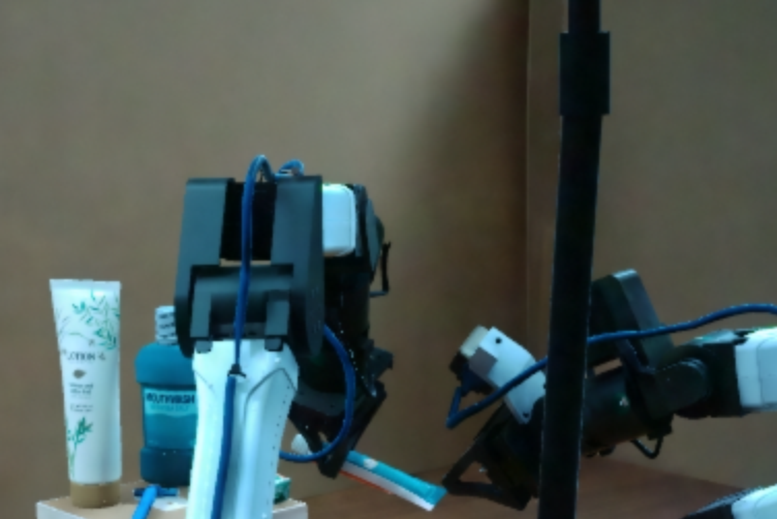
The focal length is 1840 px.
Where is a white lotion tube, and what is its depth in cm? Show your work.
Position in the image: (85, 422)
Opposite edges: (84, 281), (87, 483)
Span in pixels = √((87 − 84)² + (483 − 281)²) = 202 px
True span ≈ 18.6 cm
Distance from the camera = focal length × true span / span in pixels = 1840 × 18.6 / 202 = 169.4 cm
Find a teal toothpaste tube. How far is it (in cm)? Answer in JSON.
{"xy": [379, 474], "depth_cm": 160.4}
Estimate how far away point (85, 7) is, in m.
1.87
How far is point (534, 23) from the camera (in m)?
2.23
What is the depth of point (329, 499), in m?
2.12
